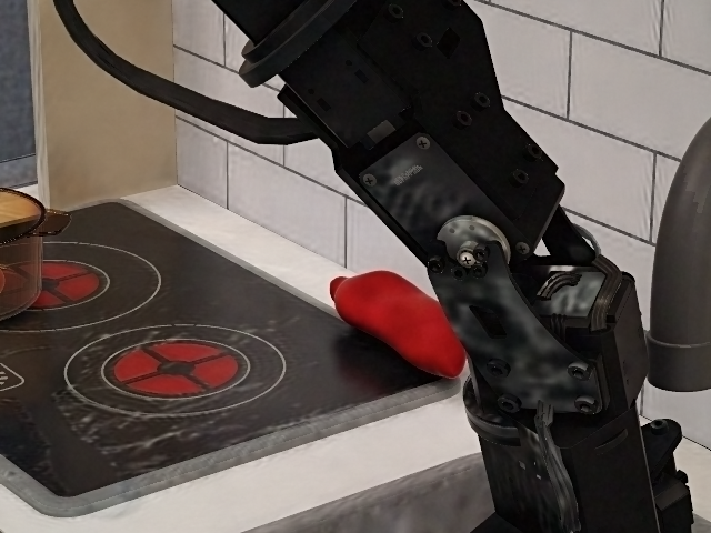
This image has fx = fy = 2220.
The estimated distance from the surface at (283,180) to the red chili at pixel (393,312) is 16.3 cm.
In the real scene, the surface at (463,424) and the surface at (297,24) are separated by 32.2 cm, point to point.
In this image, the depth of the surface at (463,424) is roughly 87.4 cm.
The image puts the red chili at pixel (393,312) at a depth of 91.3 cm.
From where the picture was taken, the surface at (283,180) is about 105.7 cm away.
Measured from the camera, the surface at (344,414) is 87.2 cm away.
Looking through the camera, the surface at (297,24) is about 58.3 cm away.
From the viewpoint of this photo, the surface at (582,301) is 62.1 cm away.
